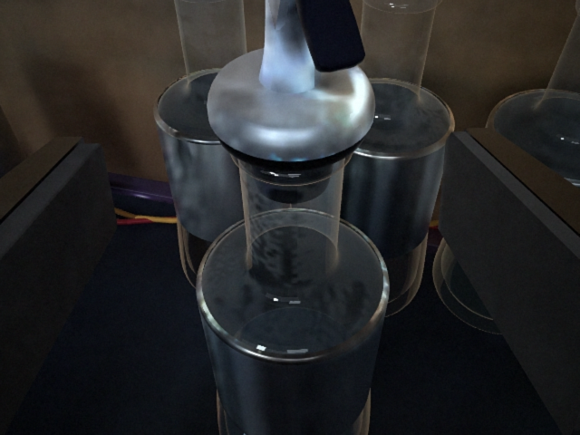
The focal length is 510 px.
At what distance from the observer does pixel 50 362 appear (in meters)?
0.243

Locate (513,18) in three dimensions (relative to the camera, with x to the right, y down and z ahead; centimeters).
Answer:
(9.1, -8.1, 20.7)

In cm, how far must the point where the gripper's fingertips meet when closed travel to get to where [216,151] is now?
12.3

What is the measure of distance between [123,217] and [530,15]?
0.784 ft

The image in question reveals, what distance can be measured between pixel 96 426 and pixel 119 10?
19.5 cm

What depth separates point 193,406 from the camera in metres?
0.227

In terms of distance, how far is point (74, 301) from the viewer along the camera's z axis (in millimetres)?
63

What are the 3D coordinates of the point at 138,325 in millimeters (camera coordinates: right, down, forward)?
(-76, 55, 257)

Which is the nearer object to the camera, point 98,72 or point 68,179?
point 68,179

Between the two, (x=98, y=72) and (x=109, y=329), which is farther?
(x=98, y=72)

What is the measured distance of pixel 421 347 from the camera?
0.247 m

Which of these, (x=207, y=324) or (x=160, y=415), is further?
(x=160, y=415)

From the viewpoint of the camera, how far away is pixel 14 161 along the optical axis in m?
0.249

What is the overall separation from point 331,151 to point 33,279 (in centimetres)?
5.9

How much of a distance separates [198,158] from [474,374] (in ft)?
0.523

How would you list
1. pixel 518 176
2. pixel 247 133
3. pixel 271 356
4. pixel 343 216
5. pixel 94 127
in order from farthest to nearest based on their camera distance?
pixel 94 127
pixel 343 216
pixel 271 356
pixel 247 133
pixel 518 176

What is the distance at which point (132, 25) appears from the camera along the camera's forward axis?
0.256 metres

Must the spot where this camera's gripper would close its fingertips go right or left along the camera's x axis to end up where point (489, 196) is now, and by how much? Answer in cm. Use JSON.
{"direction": "right", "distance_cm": 2.6}

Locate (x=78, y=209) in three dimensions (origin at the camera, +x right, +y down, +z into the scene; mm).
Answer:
(-27, -1, 65)

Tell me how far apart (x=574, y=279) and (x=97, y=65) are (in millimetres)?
283

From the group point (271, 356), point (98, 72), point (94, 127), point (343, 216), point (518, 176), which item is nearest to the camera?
point (518, 176)

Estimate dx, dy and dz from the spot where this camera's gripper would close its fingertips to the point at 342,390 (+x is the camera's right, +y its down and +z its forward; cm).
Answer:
(1.7, 5.5, 6.9)

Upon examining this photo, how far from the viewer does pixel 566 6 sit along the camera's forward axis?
19.9cm

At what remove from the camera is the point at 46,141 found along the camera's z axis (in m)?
0.336

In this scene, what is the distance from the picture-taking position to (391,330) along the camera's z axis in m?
0.254

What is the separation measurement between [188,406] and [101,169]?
179 mm

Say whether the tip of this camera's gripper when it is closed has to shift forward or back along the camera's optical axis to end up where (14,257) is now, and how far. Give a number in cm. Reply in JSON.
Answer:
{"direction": "back", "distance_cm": 3.0}
